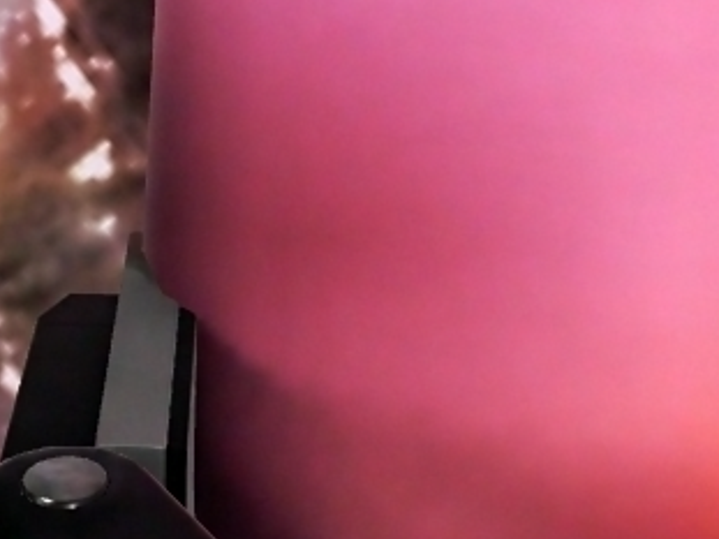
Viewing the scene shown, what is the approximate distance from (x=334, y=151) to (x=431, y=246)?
1.0 centimetres

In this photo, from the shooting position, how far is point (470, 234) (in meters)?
0.139

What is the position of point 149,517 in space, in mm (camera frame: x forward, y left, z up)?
(113, 13, -15)

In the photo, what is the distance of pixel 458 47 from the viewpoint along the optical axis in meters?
0.138

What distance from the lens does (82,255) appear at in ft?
0.626

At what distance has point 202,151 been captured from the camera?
0.143 meters

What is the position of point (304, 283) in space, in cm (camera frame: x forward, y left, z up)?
(13.9, 0.4, -0.1)

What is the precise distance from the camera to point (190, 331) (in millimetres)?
141

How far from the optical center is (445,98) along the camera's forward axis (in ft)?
0.454

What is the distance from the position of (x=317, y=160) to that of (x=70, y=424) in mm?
26

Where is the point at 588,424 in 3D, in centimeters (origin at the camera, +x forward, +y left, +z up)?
(14.1, -1.7, -1.1)

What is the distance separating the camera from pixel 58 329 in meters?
0.147

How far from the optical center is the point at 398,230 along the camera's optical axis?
139mm

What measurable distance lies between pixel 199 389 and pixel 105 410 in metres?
0.016

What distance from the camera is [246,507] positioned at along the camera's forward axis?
0.473ft
